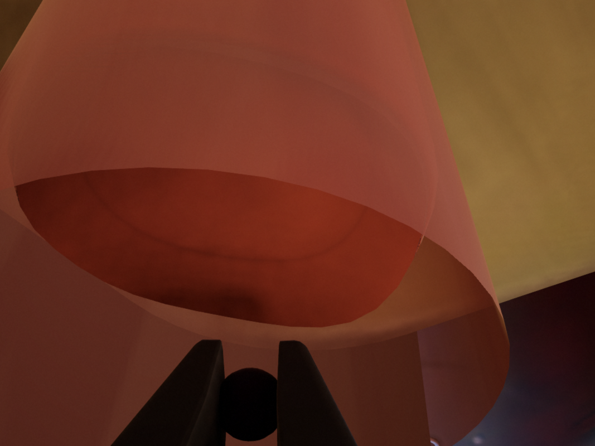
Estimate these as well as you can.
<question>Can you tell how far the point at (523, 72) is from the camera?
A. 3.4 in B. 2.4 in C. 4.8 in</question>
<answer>C.</answer>
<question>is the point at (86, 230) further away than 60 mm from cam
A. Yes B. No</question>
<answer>A.</answer>
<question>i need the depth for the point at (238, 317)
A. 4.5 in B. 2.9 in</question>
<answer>A.</answer>
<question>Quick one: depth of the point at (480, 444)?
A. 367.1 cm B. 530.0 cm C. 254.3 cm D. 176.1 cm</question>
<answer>D.</answer>
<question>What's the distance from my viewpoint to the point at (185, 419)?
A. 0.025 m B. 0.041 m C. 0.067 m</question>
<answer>C.</answer>
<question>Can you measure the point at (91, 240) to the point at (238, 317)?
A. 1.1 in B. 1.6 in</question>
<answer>A.</answer>
